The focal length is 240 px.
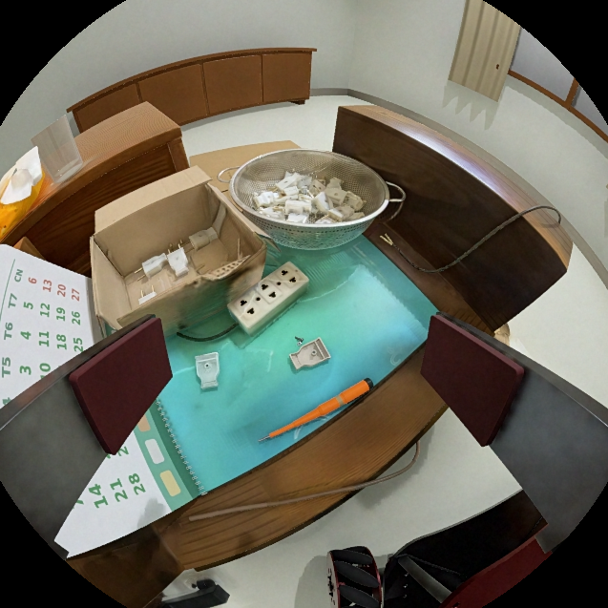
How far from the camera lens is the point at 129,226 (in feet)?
0.888

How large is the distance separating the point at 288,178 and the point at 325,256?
0.544 ft

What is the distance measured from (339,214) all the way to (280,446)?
0.337 meters

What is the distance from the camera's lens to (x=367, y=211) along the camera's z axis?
1.253 feet

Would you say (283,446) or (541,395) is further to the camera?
(283,446)

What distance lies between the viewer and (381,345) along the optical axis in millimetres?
290

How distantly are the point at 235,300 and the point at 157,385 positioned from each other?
0.740ft

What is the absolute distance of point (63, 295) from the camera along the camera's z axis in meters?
0.197

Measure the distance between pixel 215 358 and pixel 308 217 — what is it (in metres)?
0.279

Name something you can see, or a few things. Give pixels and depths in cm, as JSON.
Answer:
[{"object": "open cardboard box", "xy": [200, 290], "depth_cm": 22.8}, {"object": "white plug", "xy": [180, 261], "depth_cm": 32.6}, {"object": "white socket strip", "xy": [292, 281], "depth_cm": 30.3}]

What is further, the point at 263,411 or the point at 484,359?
the point at 263,411

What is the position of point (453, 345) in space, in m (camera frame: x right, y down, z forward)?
(0.044, 0.012, 0.062)

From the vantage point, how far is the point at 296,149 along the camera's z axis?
397 millimetres

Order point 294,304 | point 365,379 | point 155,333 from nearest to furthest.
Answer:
point 155,333, point 365,379, point 294,304

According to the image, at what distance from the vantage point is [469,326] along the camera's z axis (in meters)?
0.061

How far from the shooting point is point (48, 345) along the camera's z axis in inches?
5.78

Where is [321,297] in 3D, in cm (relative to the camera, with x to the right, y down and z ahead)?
(2.3, -0.9, 32.3)

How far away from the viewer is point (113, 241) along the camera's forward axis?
0.873 ft
